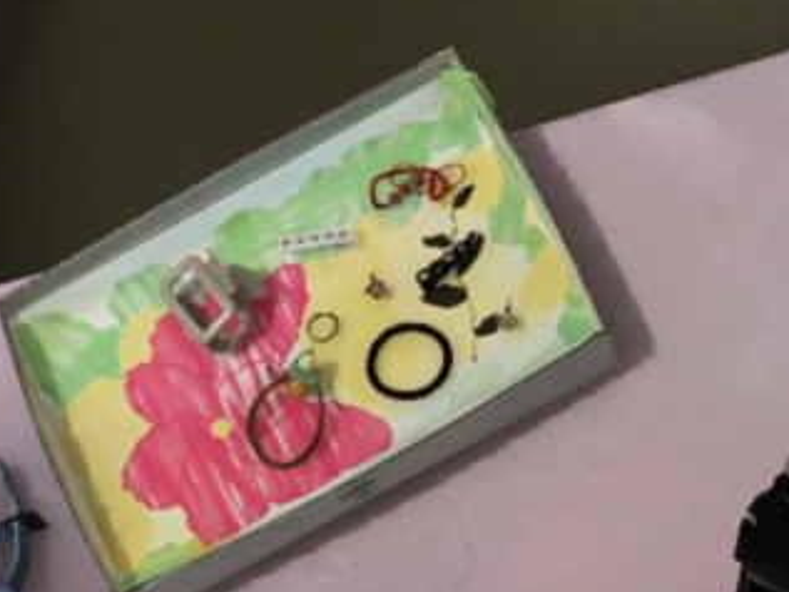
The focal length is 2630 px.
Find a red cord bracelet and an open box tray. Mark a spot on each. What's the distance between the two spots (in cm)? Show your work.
Red cord bracelet: pixel (392, 200), depth: about 176.8 cm
Open box tray: pixel (158, 473), depth: about 173.6 cm
Offset across the image: about 24.0 cm
Depth offset = 176.8 - 173.6 = 3.2 cm
Straight-line distance = sqrt(offset across the image^2 + depth offset^2) = sqrt(24.0^2 + 3.2^2) = 24.2 cm
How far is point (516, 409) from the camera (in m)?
1.672
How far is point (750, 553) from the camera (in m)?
1.427
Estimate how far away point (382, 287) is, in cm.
174.0
